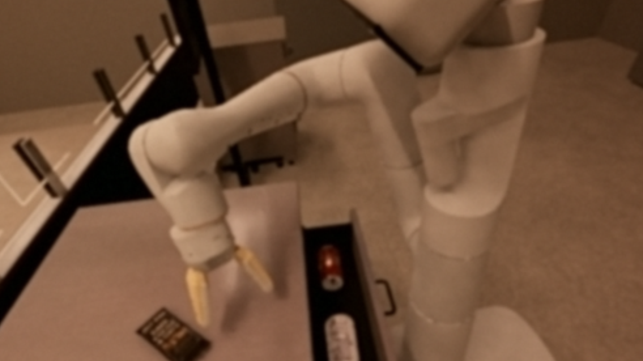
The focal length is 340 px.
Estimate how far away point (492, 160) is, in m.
0.536
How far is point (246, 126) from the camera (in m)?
0.494
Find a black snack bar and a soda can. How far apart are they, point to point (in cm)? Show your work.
Black snack bar: at (161, 338), depth ~ 57.8 cm
Soda can: at (335, 281), depth ~ 89.8 cm
Gap in the image plane ~ 32.1 cm
Depth gap = 89.8 - 57.8 = 32.0 cm
Total distance = sqrt(gap in the image plane**2 + depth gap**2) = sqrt(32.1**2 + 32.0**2) = 45.3 cm
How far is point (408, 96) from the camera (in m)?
0.613
